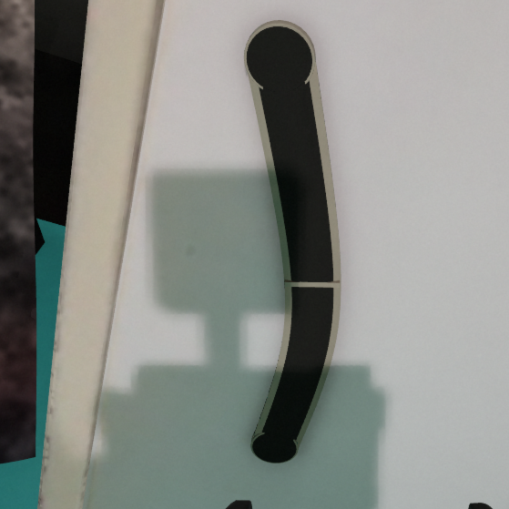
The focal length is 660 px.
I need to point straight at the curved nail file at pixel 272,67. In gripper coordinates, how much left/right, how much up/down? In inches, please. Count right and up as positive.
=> (-0.9, 2.7)
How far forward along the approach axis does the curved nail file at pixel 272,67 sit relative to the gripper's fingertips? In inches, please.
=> 3.9
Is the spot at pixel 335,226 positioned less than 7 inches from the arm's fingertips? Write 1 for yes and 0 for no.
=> 1
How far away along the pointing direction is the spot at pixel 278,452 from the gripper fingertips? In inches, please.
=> 5.3
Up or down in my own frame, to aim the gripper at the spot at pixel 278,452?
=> down
